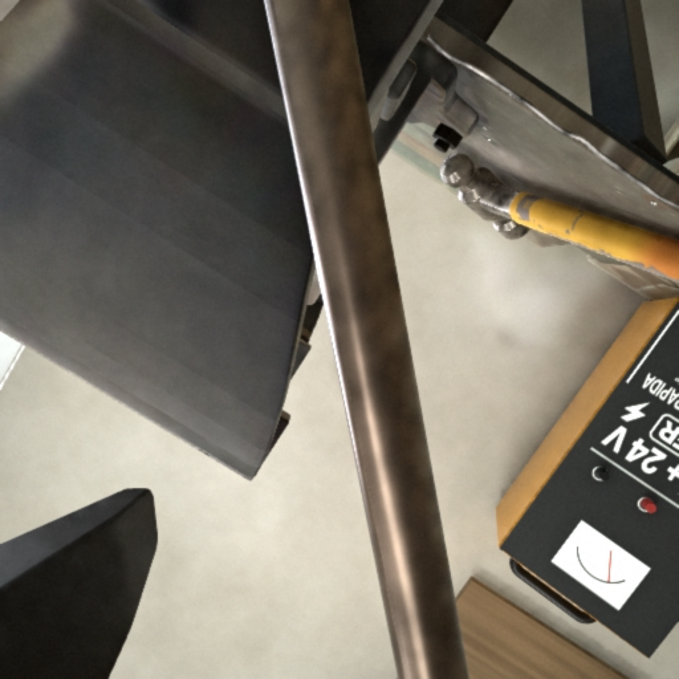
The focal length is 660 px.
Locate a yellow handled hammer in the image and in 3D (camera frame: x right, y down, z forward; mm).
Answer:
(597, 236), at (163, -65, 414)

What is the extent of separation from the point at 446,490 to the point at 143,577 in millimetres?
1010

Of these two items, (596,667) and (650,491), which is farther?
(596,667)

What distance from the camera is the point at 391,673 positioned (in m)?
1.112

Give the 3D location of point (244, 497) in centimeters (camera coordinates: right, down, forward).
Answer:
(-15.8, 26.4, 109.4)

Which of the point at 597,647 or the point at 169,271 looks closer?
the point at 169,271

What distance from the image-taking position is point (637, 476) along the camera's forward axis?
82.4 cm

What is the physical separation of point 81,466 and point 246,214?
1.073m

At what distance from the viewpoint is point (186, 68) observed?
0.142 m

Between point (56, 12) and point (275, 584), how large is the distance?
1082 millimetres

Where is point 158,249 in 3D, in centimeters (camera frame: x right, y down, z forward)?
(-4.3, -2.1, 15.5)

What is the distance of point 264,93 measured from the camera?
0.460ft

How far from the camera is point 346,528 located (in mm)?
1088

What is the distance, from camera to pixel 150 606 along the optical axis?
112.9cm

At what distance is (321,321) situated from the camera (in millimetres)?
1050

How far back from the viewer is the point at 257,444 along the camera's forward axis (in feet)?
0.587

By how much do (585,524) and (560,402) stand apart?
243mm
